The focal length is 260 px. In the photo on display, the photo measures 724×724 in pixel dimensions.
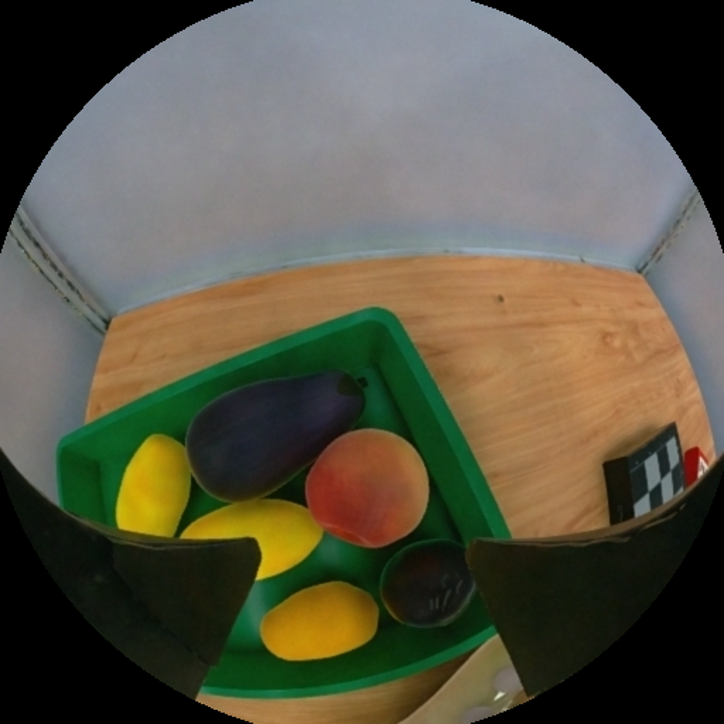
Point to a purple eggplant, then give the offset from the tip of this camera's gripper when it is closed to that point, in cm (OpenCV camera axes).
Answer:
(286, 415), offset (-4.5, -3.6, 6.6)

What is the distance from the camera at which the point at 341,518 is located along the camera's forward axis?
116 mm

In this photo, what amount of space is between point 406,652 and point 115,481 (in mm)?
309

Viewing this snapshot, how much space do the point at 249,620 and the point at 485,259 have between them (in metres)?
0.475

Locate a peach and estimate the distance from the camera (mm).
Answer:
(383, 477), 120 mm

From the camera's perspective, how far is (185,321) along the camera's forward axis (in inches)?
10.31

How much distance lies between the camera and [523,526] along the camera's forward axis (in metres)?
0.163

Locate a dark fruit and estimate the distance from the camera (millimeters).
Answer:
(430, 566), 110 millimeters

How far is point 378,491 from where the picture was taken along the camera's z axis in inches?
4.59

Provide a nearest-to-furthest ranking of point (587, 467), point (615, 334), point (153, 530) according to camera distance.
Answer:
point (153, 530)
point (587, 467)
point (615, 334)

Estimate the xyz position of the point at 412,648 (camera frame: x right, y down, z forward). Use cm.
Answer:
(3.2, 18.4, 9.1)

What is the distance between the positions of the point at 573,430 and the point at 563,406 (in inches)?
1.11

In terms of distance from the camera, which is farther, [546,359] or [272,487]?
[546,359]

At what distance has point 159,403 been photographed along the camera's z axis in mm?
152

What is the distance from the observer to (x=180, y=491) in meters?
0.147

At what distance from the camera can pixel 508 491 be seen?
0.179 metres

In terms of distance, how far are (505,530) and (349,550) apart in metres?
0.112

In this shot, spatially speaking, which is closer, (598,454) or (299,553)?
(299,553)

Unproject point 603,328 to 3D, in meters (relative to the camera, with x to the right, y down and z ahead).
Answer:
(0.350, -0.048, 0.260)

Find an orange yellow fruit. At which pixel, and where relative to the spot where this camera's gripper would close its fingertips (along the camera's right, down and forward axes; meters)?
(308, 611), offset (-0.033, 0.082, 0.023)

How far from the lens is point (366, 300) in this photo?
0.270 metres
